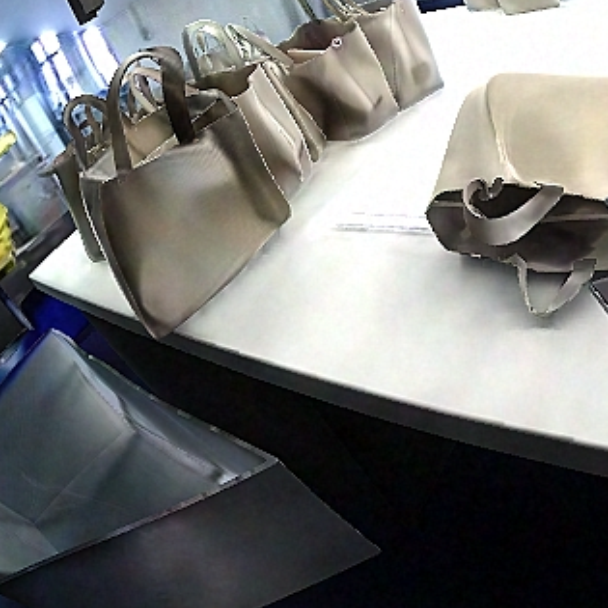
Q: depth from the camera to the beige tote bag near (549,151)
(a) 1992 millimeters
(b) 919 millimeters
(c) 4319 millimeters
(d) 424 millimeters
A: (d) 424 millimeters
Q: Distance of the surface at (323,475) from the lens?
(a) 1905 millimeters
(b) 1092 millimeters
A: (b) 1092 millimeters
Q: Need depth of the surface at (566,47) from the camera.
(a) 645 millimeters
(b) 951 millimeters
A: (b) 951 millimeters
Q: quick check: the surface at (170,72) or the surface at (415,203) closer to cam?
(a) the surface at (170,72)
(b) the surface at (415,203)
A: (a) the surface at (170,72)
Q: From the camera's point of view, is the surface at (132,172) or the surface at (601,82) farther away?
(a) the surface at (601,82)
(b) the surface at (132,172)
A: (b) the surface at (132,172)
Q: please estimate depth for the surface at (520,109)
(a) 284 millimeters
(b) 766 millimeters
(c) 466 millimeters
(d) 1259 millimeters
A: (c) 466 millimeters
